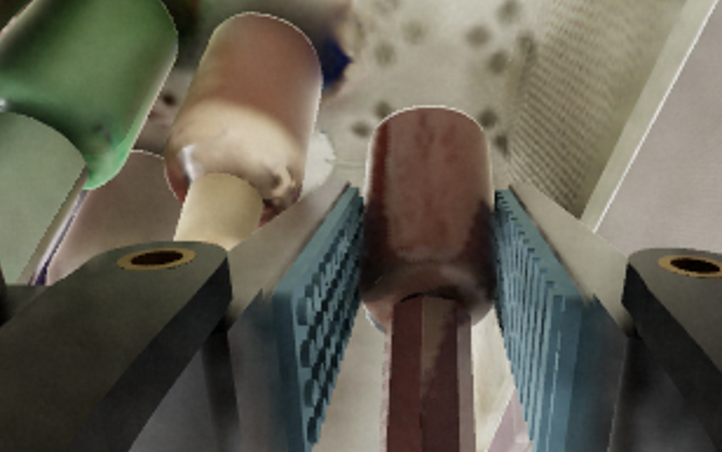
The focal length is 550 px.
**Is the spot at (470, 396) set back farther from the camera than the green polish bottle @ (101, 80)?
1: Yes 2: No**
2: No

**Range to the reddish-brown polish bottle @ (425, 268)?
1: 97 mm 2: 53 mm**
1: 97 mm

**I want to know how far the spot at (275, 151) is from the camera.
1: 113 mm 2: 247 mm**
1: 113 mm

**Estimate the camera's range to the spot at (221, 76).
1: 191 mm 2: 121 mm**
2: 121 mm

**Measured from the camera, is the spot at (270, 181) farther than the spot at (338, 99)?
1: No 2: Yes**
1: No

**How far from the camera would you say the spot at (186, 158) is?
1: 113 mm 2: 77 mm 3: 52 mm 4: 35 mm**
1: 113 mm

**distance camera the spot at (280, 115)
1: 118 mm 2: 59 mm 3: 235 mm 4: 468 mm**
1: 118 mm

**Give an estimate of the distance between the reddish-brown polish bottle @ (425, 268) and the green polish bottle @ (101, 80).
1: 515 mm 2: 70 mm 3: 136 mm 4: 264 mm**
2: 70 mm

